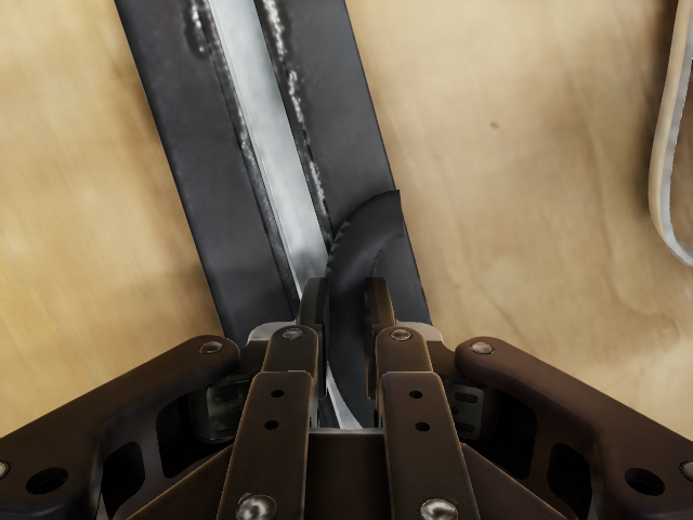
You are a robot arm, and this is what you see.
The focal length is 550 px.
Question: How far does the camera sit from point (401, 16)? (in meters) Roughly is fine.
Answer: 0.18

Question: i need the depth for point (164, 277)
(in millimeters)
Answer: 195

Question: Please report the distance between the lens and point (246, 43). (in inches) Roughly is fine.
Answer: 7

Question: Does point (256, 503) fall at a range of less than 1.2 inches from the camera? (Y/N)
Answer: N.

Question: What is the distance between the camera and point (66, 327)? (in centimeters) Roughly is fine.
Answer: 20

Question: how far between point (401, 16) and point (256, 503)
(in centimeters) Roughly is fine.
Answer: 16

